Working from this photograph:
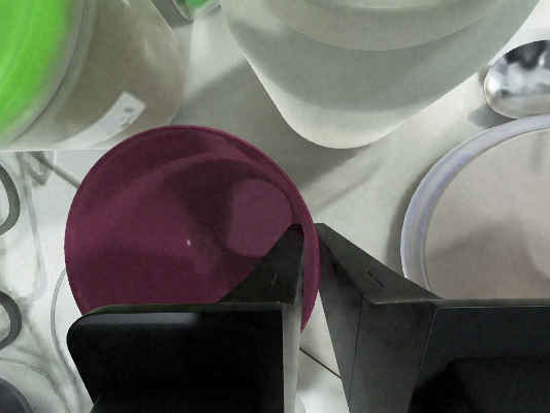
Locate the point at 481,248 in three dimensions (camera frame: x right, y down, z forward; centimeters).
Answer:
(12.1, 2.5, 17.0)

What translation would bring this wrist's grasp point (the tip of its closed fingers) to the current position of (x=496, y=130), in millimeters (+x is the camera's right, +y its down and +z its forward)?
(120, -56, 59)

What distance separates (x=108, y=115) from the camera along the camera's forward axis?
153mm

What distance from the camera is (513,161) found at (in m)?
0.16

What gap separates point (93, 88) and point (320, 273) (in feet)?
0.41

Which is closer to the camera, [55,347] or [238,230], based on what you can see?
[238,230]

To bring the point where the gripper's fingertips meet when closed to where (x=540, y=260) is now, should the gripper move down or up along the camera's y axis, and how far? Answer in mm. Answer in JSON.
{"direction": "down", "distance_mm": 20}

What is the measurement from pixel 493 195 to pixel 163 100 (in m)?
0.21

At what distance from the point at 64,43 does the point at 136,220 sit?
0.07 meters

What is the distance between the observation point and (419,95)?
81mm

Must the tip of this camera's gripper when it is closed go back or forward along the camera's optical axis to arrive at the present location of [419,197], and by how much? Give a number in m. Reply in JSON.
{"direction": "forward", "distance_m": 0.071}

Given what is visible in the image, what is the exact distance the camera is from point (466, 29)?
0.222 feet

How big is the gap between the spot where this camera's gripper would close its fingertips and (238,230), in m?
0.10

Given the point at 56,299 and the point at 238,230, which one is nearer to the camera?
the point at 238,230

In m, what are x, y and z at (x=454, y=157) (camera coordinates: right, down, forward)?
(0.109, -0.030, 0.176)

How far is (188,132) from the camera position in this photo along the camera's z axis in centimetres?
9.6

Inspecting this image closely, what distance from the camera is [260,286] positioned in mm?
64

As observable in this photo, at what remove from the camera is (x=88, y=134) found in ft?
0.51

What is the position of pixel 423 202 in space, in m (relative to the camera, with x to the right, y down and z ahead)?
(0.092, -0.002, 0.181)

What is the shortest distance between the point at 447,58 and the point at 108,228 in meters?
0.13

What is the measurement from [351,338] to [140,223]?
10.7cm

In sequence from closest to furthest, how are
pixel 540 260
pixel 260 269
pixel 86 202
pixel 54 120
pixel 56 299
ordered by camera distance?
pixel 260 269
pixel 86 202
pixel 54 120
pixel 540 260
pixel 56 299

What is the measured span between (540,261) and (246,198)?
17.9cm

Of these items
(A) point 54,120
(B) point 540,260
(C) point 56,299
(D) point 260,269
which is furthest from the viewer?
(C) point 56,299

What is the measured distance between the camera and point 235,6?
0.08 m

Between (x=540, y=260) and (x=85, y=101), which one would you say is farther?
(x=540, y=260)

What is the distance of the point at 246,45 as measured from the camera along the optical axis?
0.09 meters
